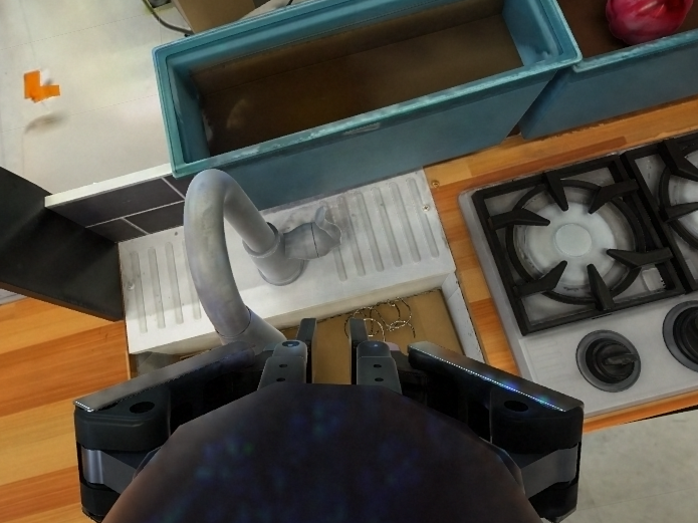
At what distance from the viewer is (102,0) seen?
1.296 meters

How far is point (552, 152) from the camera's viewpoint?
431 mm

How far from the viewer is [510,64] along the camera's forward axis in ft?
1.014

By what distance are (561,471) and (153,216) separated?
1.285ft

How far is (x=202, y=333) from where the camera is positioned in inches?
15.98

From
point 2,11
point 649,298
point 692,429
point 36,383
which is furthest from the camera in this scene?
point 2,11

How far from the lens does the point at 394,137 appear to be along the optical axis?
303 mm

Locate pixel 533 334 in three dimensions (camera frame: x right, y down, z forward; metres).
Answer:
(0.159, 0.063, 0.372)

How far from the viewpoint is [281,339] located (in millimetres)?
260

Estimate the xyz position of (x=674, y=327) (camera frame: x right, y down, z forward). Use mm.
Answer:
(270, 55, 360)

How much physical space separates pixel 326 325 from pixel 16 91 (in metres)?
1.334

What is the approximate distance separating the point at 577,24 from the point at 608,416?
0.312 meters

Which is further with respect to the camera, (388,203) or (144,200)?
(388,203)

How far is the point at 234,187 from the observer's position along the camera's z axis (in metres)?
0.246

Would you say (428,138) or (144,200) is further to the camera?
(144,200)

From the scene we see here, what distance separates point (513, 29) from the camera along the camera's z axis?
310mm

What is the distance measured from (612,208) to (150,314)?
450 mm
